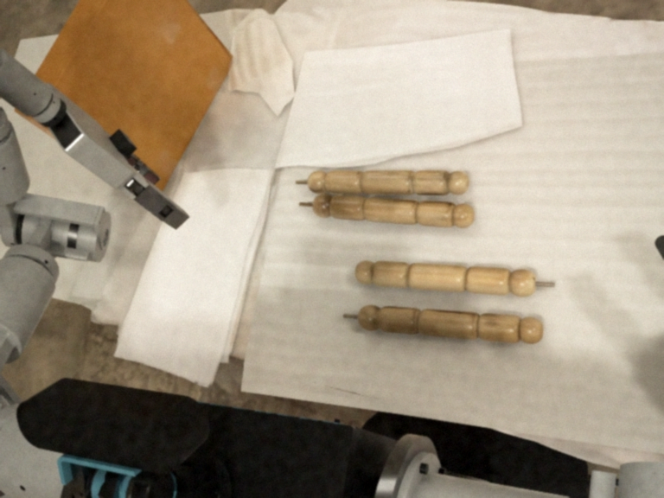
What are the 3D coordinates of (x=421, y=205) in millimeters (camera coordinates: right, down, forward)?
(163, -80, 1332)

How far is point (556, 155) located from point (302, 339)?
57.8cm

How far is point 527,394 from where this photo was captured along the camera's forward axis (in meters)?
1.196

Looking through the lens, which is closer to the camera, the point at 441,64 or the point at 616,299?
the point at 616,299

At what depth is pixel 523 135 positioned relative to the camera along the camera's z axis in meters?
1.351

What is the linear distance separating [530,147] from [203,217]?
68.6cm

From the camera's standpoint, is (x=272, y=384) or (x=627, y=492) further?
(x=272, y=384)

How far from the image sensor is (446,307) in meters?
1.298

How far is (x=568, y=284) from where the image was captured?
1.229 metres

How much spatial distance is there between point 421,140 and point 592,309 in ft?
1.499

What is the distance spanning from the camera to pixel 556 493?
1531 millimetres

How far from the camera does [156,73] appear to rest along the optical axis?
151.1cm

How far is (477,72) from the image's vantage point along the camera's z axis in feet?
4.668

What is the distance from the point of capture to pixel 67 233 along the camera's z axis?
44.77 inches

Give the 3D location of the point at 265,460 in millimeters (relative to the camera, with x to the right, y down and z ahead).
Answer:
(-61, 195, 672)

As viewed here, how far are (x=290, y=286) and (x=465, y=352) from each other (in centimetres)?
37.3

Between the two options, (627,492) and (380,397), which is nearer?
(627,492)
